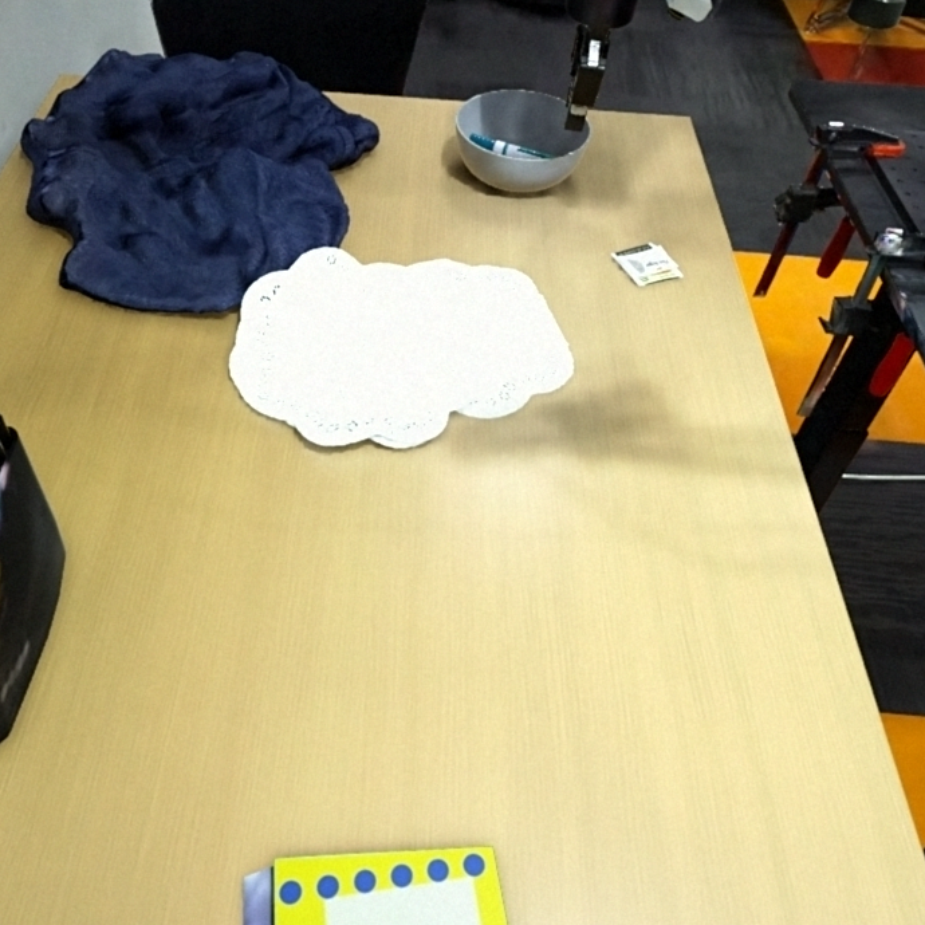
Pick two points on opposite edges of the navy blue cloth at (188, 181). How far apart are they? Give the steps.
Actual size ≈ 36.0 cm
Edges: (31, 178), (336, 184)
Size in the image = √((336 - 31)² + (184 - 178)²) = 305 px
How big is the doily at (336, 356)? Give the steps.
Actual size ≈ 25.2 cm
Edges: (237, 336), (479, 385)
Size in the image = √((479 - 237)² + (385 - 336)²) = 247 px
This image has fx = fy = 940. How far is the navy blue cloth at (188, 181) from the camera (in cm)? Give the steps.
Depth = focal length × actual size / size in the image = 940 × 36.0 / 305 = 111.0 cm
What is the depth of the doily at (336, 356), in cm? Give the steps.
Depth = focal length × actual size / size in the image = 940 × 25.2 / 247 = 95.9 cm
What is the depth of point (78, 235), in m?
1.054
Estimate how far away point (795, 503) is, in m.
0.869
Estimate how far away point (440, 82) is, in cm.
289.0
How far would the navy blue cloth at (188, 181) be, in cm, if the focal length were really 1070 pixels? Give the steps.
Depth = focal length × actual size / size in the image = 1070 × 36.0 / 305 = 126.3 cm
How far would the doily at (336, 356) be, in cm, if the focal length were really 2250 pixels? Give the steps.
Depth = focal length × actual size / size in the image = 2250 × 25.2 / 247 = 229.6 cm
